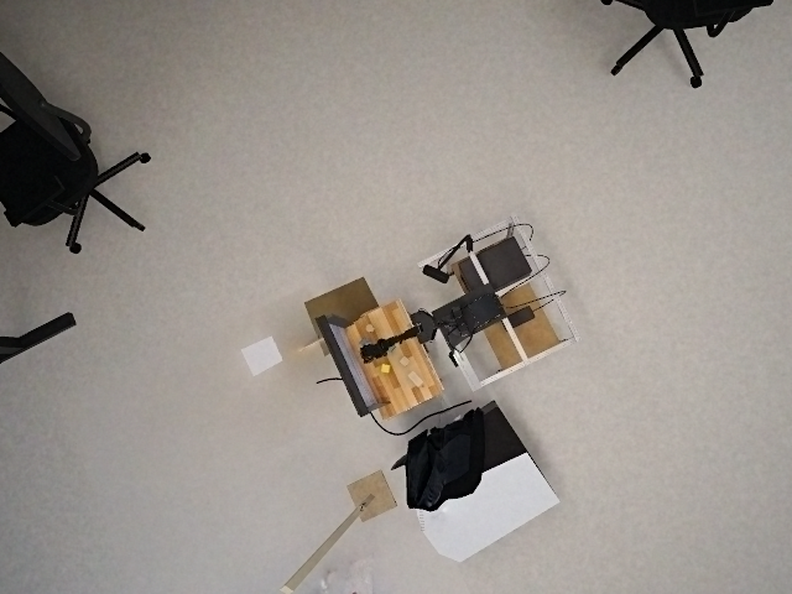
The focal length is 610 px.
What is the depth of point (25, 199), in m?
2.504
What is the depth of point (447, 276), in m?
1.996
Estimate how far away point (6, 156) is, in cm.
278.6
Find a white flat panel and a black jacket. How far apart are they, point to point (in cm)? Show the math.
White flat panel: at (458, 533), depth ≈ 229.8 cm
Black jacket: at (448, 477), depth ≈ 228.5 cm
Difference across the image ≈ 22.1 cm
Depth difference = 229.8 − 228.5 = 1.3 cm
Distance = √(difference across the image² + depth difference²) = √(22.1² + 1.3²) = 22.1 cm
